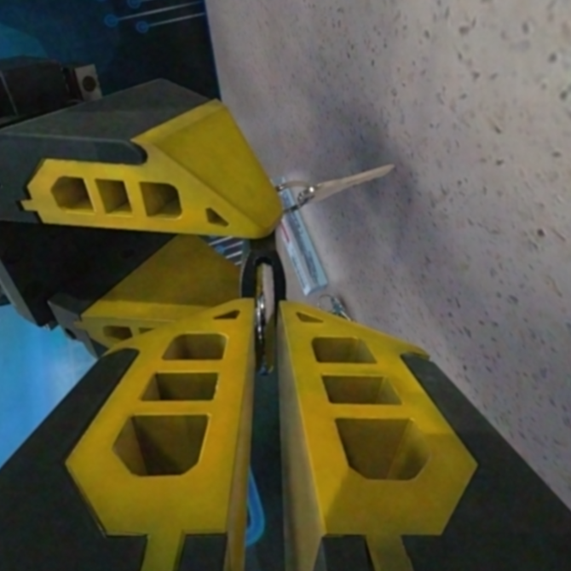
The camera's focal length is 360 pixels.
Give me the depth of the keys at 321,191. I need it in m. 0.135 meters
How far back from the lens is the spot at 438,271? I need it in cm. 15.4 centimeters
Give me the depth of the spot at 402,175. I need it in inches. 5.9 inches
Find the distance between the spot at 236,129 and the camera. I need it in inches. 3.9 inches
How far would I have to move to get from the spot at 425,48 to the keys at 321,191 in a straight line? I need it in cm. 5.7 centimeters
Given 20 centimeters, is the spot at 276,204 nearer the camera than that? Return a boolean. true
